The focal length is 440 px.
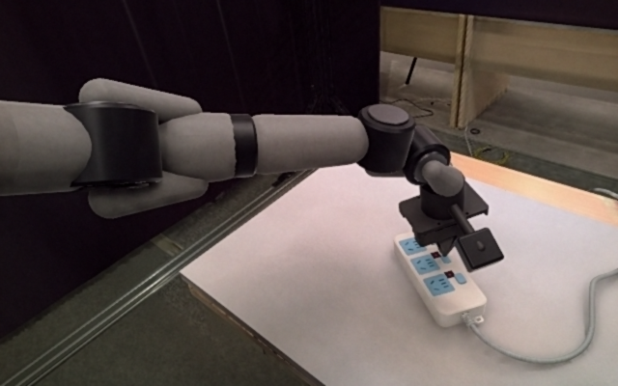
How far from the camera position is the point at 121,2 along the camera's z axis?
1372mm

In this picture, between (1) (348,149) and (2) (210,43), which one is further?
(2) (210,43)

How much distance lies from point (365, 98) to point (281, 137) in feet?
5.82

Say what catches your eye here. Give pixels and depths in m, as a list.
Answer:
- white power strip (430, 276): 0.633 m
- grey power cord (575, 353): 0.541 m

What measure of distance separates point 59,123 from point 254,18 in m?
1.68

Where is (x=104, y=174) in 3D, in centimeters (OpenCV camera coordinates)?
(-15.7, -1.4, 33.8)

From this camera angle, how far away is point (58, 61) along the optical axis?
4.269 feet

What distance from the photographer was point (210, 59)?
1.73m

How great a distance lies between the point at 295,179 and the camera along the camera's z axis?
6.576 ft

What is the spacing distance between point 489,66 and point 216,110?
1.23 metres

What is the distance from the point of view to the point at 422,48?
215.7 centimetres

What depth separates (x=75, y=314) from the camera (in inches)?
59.91

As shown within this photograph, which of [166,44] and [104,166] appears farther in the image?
[166,44]

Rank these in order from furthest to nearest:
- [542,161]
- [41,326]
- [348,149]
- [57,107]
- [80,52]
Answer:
1. [542,161]
2. [41,326]
3. [80,52]
4. [348,149]
5. [57,107]

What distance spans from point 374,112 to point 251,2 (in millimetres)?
1545

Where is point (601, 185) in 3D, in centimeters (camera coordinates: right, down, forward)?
(118.1, -2.9, 178.2)

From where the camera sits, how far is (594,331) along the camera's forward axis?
56.0 cm

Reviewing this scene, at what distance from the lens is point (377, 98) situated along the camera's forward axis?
209.3 centimetres
